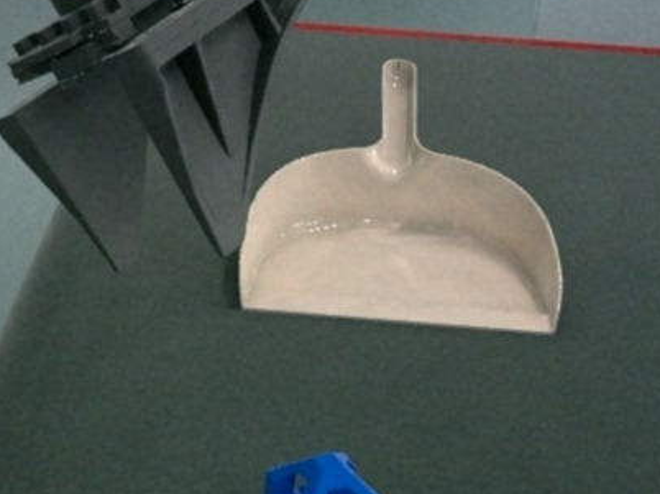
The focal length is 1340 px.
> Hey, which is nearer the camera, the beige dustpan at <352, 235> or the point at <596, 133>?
beige dustpan at <352, 235>
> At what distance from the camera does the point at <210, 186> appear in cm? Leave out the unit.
48.3
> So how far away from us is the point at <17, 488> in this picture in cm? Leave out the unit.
77.2
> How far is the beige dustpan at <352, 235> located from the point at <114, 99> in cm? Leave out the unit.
53.0
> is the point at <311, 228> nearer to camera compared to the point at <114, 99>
No
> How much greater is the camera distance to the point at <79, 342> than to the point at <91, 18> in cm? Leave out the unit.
44.6
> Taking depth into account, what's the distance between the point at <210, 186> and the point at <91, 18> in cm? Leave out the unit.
7.3
